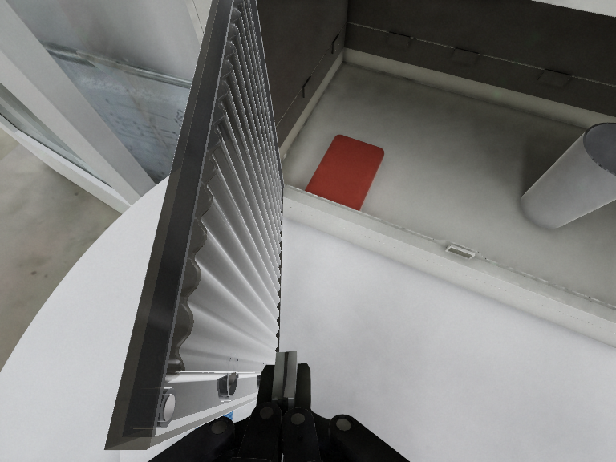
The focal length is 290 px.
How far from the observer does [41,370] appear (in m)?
0.285

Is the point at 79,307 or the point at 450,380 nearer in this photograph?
the point at 450,380

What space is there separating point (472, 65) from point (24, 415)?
63.2cm

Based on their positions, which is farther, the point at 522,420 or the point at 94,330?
the point at 94,330

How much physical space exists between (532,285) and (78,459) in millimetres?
429

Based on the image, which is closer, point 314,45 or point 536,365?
point 536,365

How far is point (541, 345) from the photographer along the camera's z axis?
0.287 m

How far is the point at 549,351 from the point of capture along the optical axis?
0.933ft

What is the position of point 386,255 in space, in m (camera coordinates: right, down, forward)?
(0.087, 0.027, 0.326)

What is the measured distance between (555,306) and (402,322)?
5.36 inches

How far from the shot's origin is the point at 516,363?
28.0 cm

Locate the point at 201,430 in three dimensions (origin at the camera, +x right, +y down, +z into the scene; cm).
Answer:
(-3.9, 7.3, 10.8)

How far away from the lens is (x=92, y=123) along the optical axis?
1.516ft

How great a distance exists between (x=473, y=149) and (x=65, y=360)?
0.523m

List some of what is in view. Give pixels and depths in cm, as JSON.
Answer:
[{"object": "cup", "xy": [572, 192], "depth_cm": 27.9}]

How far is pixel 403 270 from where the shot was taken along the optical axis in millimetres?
323

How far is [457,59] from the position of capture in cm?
39.4

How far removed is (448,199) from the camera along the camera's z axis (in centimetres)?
35.4
